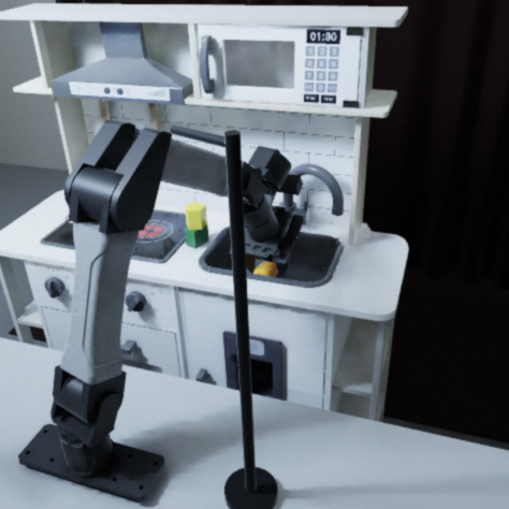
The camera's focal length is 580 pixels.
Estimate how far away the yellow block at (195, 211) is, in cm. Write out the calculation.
Physical size ≈ 5.2 cm
Opposite edges: (194, 202), (197, 229)
Size in the image = √((197 − 194)² + (229 − 202)²) = 27 px
Depth = focal length × physical size / size in the image = 580 × 5.2 / 27 = 111.7 cm
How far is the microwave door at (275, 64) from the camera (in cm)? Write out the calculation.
Physical size ≈ 25.5 cm
Opposite edges: (199, 63), (359, 66)
Size in the image = √((359 − 199)² + (66 − 63)²) = 160 px
Depth = focal length × physical size / size in the image = 580 × 25.5 / 160 = 92.4 cm
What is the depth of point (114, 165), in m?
0.711
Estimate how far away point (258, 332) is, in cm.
101.6
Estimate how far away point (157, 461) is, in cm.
79.5
